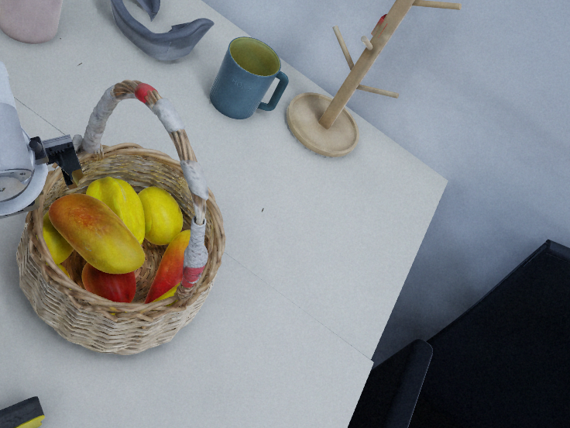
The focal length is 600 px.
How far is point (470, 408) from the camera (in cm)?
114.3
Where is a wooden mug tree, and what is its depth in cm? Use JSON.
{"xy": [329, 116], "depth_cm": 94.0}
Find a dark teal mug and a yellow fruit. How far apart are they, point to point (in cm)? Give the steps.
Dark teal mug: at (252, 55), depth ≈ 89.6 cm
Yellow fruit: at (168, 215), depth ≈ 67.2 cm
Offset in the image plane ≈ 23.8 cm
Depth offset = 89.6 − 67.2 = 22.4 cm
Total distance = √(offset in the image plane² + depth offset²) = √(23.8² + 22.4²) = 32.7 cm
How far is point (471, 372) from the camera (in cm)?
110.9
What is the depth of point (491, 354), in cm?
107.4
